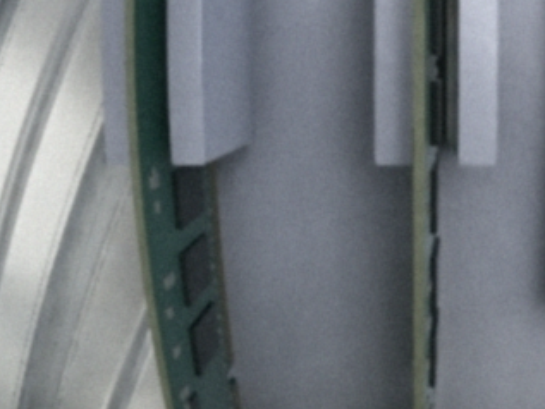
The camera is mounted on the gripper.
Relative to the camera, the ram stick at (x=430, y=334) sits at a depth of 0.08 m.
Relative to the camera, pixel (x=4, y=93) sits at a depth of 0.12 m.
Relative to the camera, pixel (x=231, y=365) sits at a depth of 0.11 m.
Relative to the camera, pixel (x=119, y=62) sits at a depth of 0.08 m.
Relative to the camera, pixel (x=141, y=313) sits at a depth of 0.12 m.
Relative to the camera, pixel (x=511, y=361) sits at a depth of 0.10 m.
